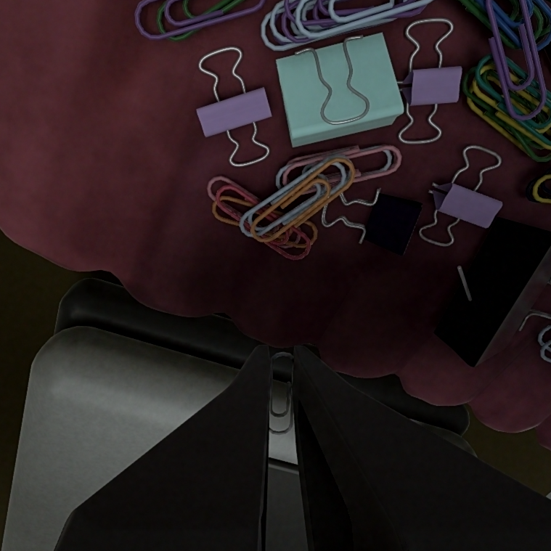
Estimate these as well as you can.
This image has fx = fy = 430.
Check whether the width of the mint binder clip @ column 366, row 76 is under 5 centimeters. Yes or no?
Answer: yes
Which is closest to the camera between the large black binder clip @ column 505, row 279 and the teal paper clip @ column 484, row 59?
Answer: the teal paper clip
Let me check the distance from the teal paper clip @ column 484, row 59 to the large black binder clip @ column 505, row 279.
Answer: 5.4 centimeters
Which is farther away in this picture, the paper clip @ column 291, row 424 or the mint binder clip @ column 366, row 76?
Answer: the paper clip
